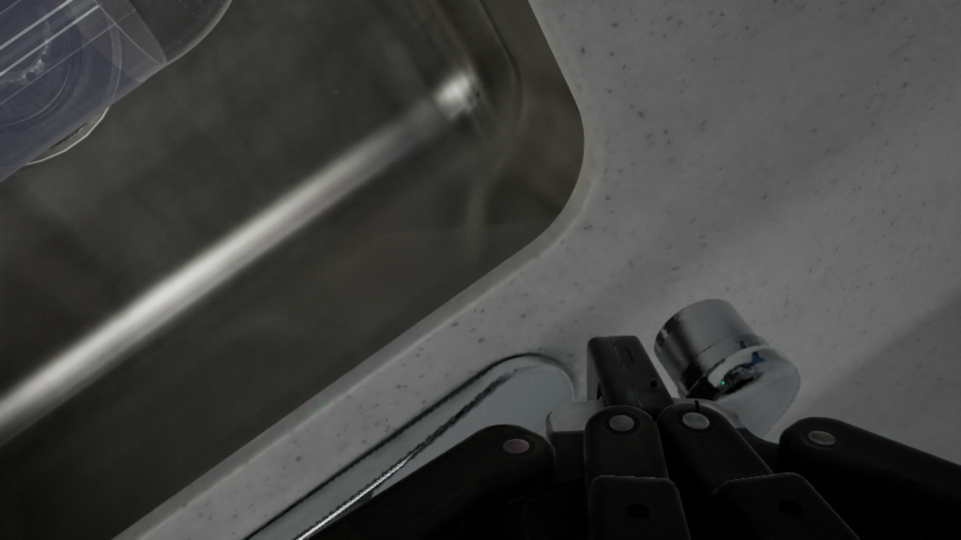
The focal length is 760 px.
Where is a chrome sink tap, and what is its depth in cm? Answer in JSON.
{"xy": [721, 366], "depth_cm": 15.8}
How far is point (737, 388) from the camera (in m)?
0.16
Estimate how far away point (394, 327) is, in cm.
33.7
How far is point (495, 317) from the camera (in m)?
0.32
